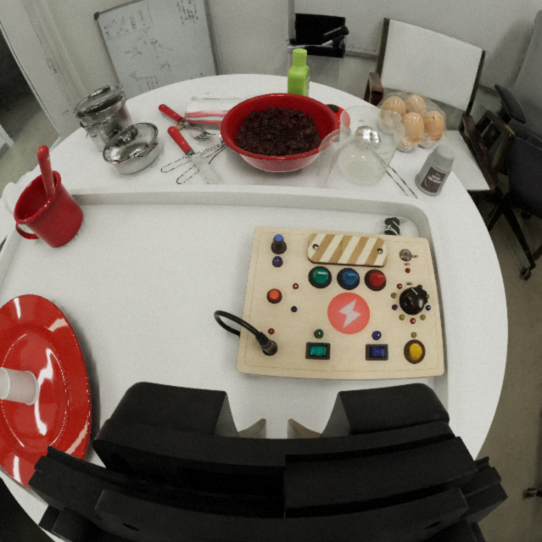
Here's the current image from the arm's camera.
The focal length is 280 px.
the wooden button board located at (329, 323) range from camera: 24.3 centimetres
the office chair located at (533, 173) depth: 72.9 centimetres
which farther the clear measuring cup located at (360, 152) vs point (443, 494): The clear measuring cup located at (360, 152)
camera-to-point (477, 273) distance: 29.0 centimetres
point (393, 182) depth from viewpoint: 35.4 centimetres
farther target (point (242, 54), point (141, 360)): Point (242, 54)
